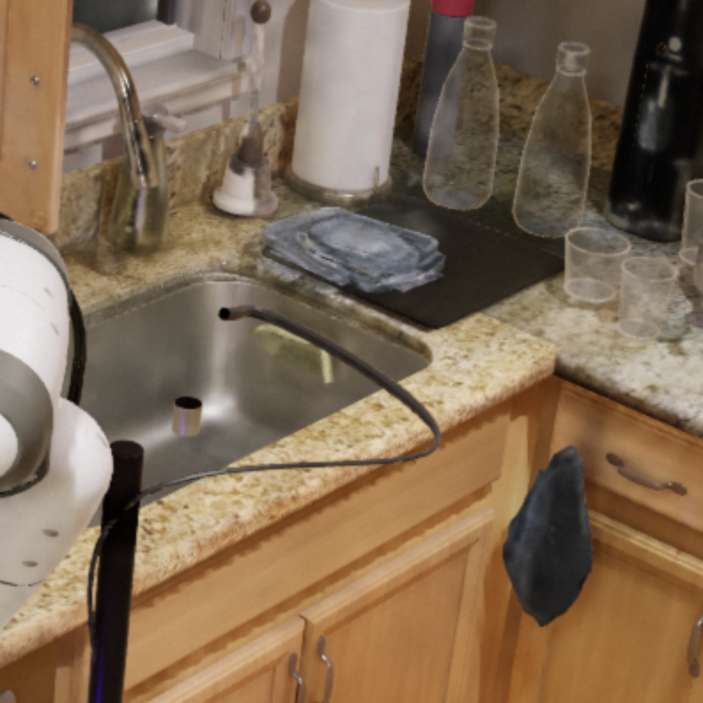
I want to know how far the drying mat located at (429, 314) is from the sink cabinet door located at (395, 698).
Close to 0.52 meters.

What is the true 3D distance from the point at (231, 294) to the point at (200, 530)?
Looks like 0.74 meters.

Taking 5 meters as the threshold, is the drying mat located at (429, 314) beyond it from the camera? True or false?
False

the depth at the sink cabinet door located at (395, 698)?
3.34 meters, roughly.

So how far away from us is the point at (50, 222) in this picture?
2.24 meters from the camera.

